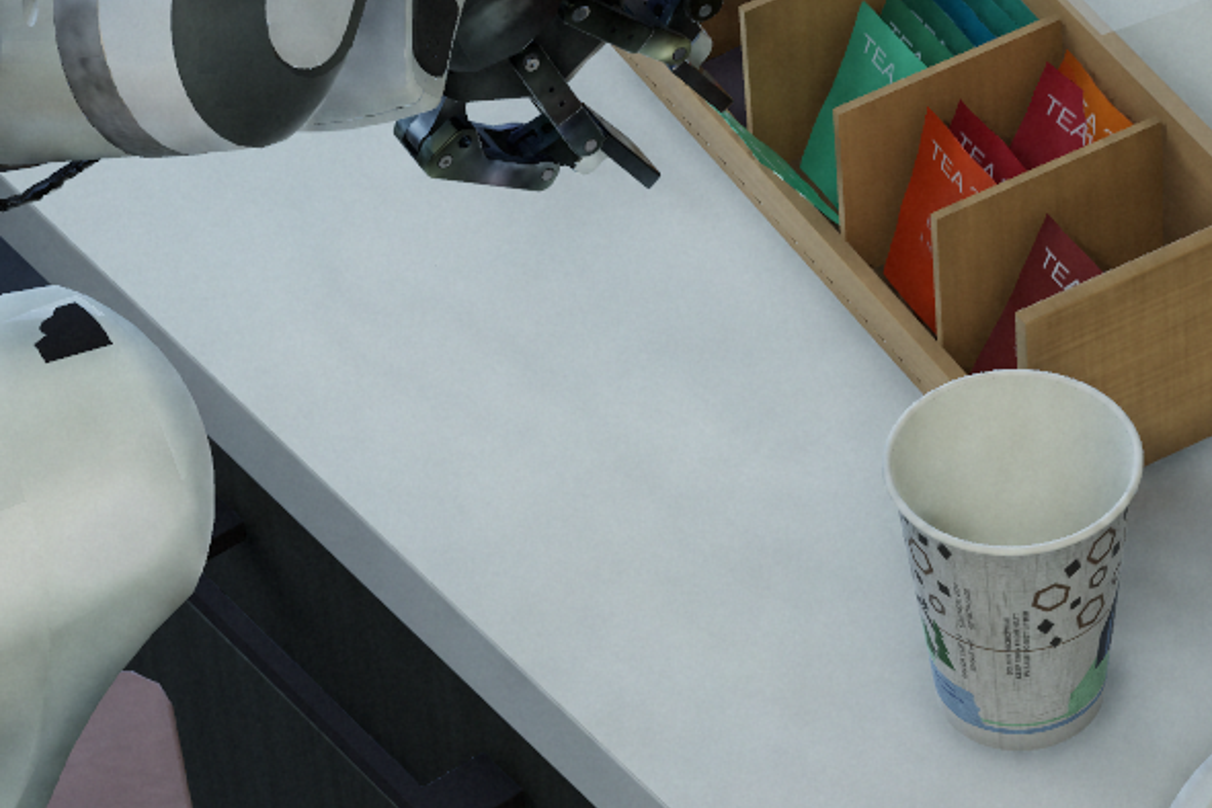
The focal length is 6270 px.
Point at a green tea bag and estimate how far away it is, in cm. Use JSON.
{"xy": [804, 187], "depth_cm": 235.8}
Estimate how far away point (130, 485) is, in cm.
164.1
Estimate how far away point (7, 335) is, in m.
1.648
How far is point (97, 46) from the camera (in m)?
2.029
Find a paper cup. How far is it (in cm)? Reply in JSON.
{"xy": [1026, 591], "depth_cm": 211.6}
